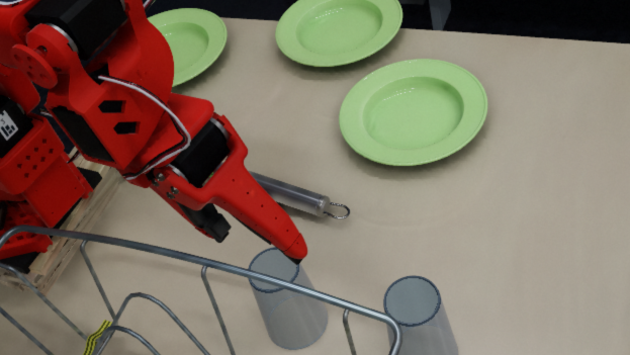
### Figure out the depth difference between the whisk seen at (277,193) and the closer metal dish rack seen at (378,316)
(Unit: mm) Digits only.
187

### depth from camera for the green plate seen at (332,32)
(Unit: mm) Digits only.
769

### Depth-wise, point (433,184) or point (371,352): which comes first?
point (371,352)

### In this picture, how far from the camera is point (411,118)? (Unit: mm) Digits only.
667

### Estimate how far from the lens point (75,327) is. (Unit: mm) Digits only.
582

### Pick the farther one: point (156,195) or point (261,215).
point (156,195)

